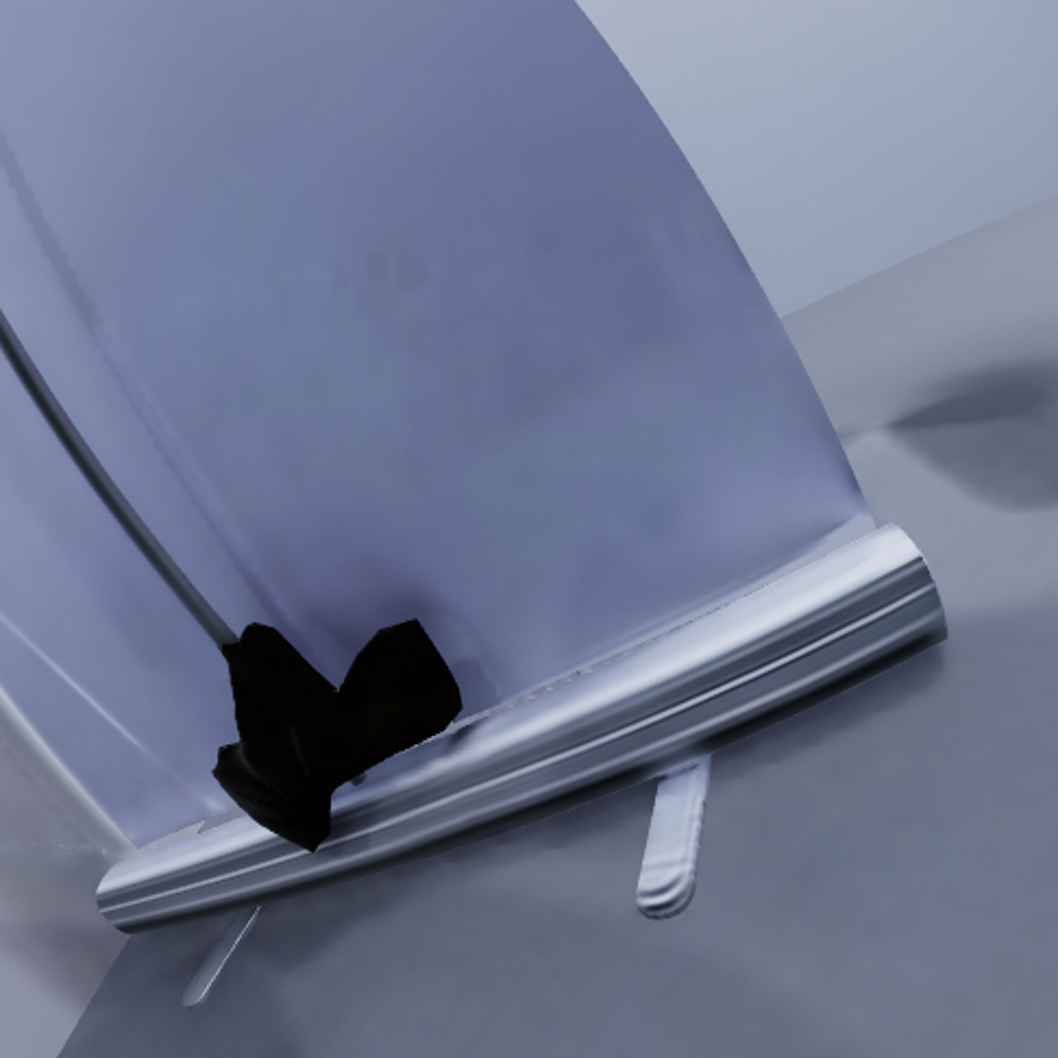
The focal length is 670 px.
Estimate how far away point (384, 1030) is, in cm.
37.0
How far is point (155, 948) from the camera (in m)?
0.605
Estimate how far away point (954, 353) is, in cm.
80.1
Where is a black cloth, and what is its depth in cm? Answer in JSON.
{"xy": [366, 726], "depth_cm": 43.8}
